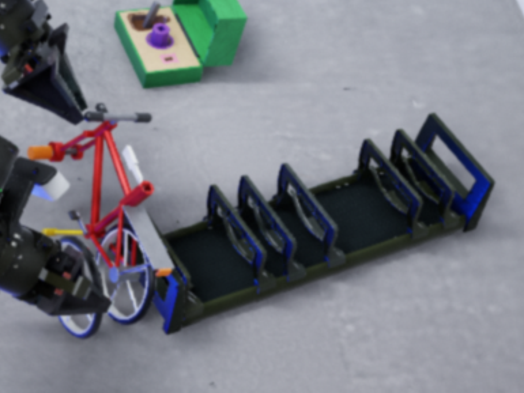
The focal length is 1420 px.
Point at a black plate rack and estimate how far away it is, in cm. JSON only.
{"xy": [432, 197], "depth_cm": 156.7}
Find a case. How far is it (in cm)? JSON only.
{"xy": [199, 3], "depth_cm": 174.9}
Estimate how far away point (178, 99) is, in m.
1.658
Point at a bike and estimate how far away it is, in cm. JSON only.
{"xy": [150, 254], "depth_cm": 134.0}
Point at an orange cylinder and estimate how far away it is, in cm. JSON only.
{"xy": [48, 152], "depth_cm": 145.3}
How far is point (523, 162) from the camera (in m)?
1.674
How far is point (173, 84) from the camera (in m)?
1.674
